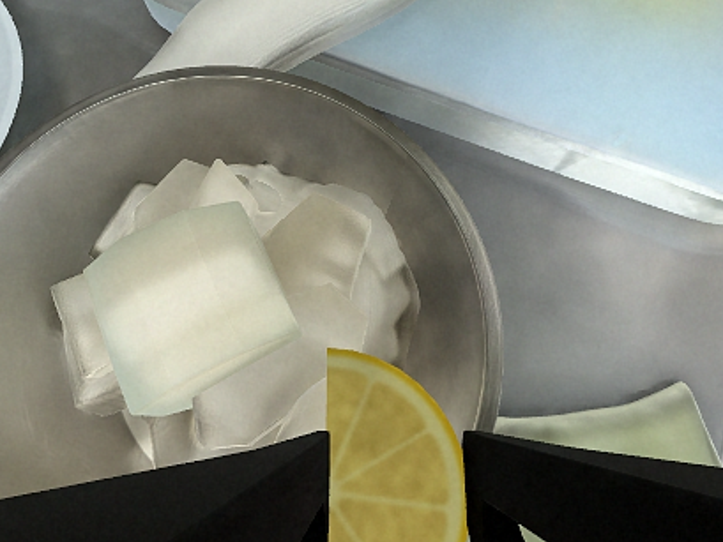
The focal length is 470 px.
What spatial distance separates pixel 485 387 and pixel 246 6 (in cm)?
16.7

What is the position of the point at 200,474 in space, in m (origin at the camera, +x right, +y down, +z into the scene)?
(-0.014, 0.017, 0.040)

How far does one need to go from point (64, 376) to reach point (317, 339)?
0.118 meters

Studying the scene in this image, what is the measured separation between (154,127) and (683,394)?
9.29 inches

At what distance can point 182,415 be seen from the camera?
6.18 inches

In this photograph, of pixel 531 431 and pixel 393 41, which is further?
pixel 393 41

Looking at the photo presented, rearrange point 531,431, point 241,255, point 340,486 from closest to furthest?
point 340,486 < point 241,255 < point 531,431

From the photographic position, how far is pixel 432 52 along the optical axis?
0.226m

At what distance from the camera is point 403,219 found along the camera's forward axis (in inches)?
7.10

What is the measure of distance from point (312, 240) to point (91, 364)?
0.079 m

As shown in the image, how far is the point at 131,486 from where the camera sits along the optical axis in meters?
0.034

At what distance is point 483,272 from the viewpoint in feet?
0.465

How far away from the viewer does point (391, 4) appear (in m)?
0.206

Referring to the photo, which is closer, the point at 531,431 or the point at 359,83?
the point at 531,431

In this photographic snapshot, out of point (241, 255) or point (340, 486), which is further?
point (241, 255)

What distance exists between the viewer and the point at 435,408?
3.62 inches

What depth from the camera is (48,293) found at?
18.0cm

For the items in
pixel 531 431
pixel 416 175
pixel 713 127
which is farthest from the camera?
pixel 713 127

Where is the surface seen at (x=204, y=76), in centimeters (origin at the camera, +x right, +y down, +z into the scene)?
(-5.5, -6.8, 16.1)

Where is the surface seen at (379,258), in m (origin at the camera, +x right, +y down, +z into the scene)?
(0.006, -0.005, 0.173)

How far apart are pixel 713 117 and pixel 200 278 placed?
239 mm

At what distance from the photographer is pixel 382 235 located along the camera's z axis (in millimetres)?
176
